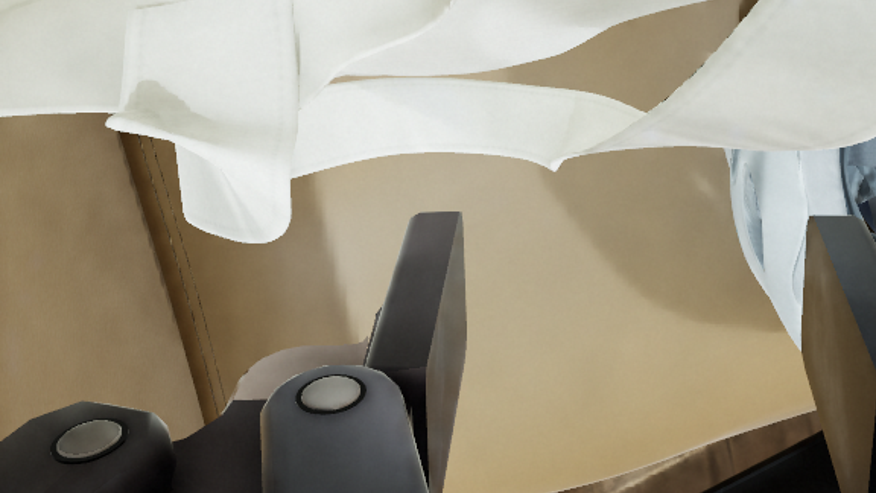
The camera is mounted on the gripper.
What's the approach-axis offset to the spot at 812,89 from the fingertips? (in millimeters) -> About 60 millimeters.
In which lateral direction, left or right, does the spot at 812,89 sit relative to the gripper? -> Hmm, right.
